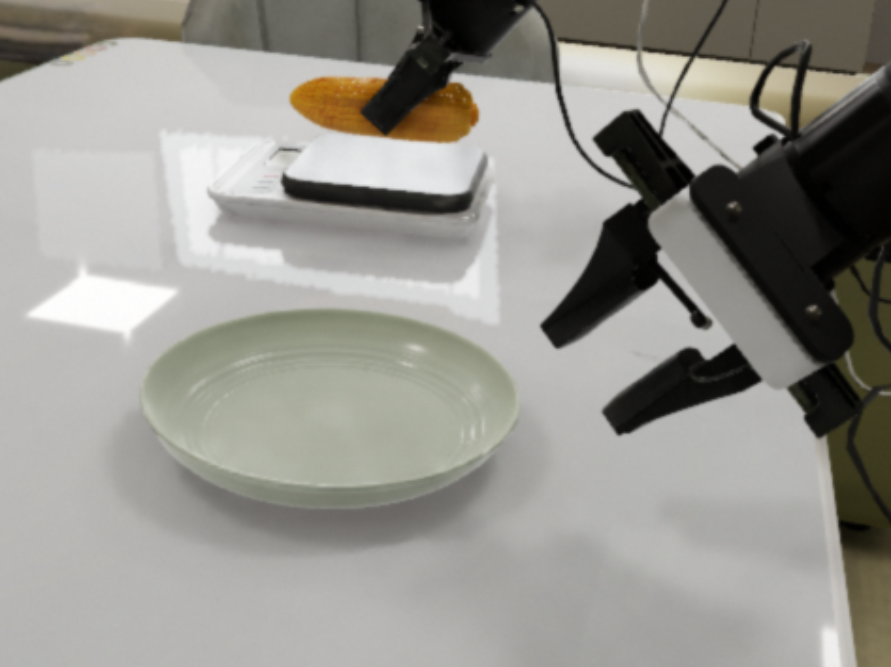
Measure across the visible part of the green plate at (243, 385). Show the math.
Real span ≈ 18.6 cm
Opposite edges: (141, 407), (519, 407)
Span in pixels = 519 − 141 = 378 px
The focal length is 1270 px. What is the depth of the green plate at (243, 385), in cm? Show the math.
Depth = focal length × real span ÷ span in pixels = 1270 × 18.6 ÷ 378 = 62.5 cm
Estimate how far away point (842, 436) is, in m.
1.865
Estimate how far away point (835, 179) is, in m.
0.483
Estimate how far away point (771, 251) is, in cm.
45.3
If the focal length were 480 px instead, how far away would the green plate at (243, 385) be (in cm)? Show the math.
Depth = focal length × real span ÷ span in pixels = 480 × 18.6 ÷ 378 = 23.6 cm
